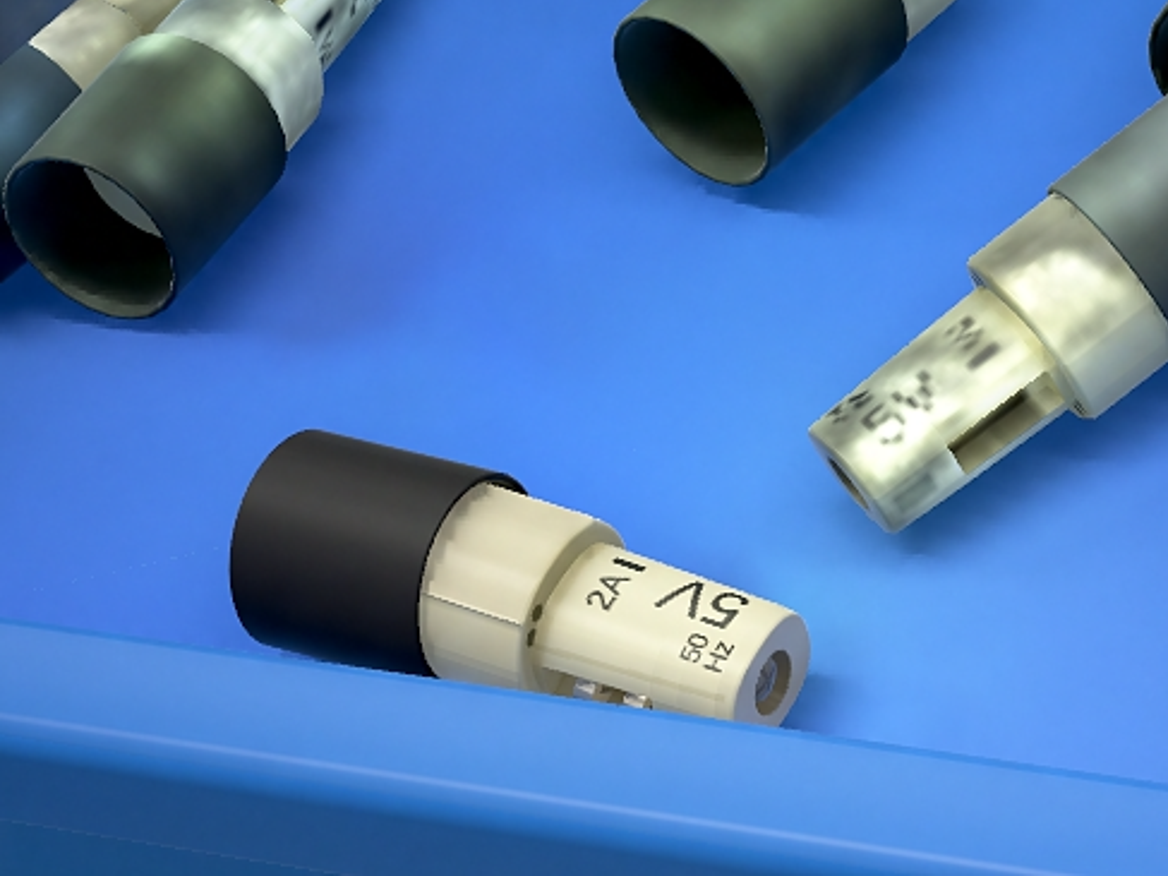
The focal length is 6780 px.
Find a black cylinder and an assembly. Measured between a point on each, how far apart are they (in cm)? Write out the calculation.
Black cylinder: at (322, 517), depth ~ 66.3 cm
Assembly: at (1123, 289), depth ~ 66.1 cm
Gap in the image plane ~ 8.1 cm
Depth gap = 66.3 - 66.1 = 0.2 cm
Distance = sqrt(gap in the image plane**2 + depth gap**2) = sqrt(8.1**2 + 0.2**2) = 8.1 cm
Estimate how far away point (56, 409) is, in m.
0.72
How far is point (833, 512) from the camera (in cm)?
67.5
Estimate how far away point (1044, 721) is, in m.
0.65
